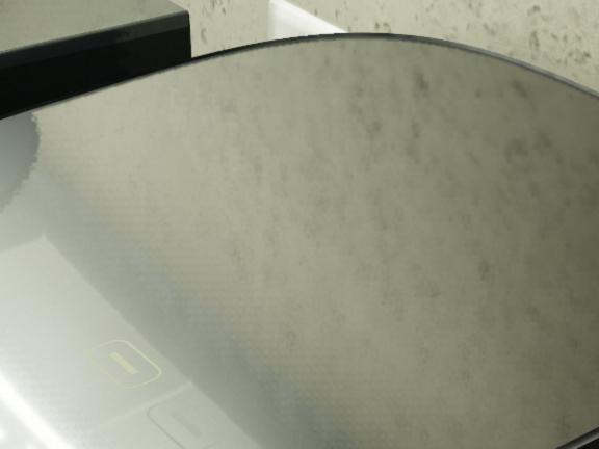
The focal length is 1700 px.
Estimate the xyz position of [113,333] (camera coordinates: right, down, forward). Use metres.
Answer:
(-0.048, 0.028, 0.442)

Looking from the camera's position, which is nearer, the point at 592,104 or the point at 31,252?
the point at 31,252

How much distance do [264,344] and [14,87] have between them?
0.888 ft

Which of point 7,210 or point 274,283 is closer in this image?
point 274,283

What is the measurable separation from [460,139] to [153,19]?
0.203 m

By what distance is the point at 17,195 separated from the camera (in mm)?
513

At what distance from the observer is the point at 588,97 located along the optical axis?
0.552 meters

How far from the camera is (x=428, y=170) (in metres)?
0.513

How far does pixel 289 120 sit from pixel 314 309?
11.8 cm

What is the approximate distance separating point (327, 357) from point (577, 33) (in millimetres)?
213

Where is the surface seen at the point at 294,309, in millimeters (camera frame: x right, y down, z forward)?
(-1, 22, 447)

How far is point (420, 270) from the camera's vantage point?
461mm

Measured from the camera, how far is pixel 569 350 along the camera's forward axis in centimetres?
42.2

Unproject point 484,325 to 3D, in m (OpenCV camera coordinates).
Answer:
(0.047, 0.026, 0.435)

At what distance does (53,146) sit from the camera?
54.3 cm

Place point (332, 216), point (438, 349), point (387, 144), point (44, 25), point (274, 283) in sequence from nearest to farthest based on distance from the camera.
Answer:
1. point (438, 349)
2. point (274, 283)
3. point (332, 216)
4. point (387, 144)
5. point (44, 25)

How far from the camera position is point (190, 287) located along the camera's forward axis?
1.509ft

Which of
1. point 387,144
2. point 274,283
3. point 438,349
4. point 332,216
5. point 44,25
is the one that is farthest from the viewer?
point 44,25

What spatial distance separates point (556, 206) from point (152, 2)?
0.893ft

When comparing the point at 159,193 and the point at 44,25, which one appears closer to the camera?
the point at 159,193

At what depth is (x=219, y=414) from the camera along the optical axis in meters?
0.406

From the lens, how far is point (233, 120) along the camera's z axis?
55.2 cm

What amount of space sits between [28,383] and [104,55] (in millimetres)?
283
